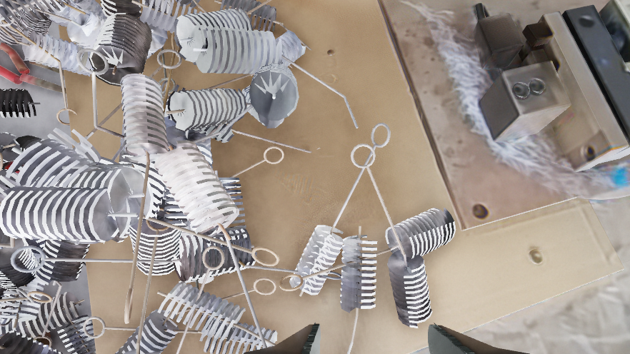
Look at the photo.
Input: Could you tell me how far to the left or right the bending fixture seen at (577, 44) is from the fingers? Use cm.
Output: 13.7 right
Input: whats the distance gripper tips -> the spot at pixel (160, 108)
Use cm. Just the number.
Output: 13.4
Input: How far must you still advance to be level with the bending fixture seen at (577, 44)? Use cm. Just the number.
Output: 12.4
Input: how far is the spot at pixel (620, 202) in front of gripper along the direction its pointing
Use cm. Just the number.
Output: 14.1
Input: hmm, the spot at pixel (620, 202)... left of my hand or right?
Output: right
Input: What's the planar correction from the current tool axis to the spot at pixel (625, 106)? Use cm.
Output: 15.5 right, 8.9 up
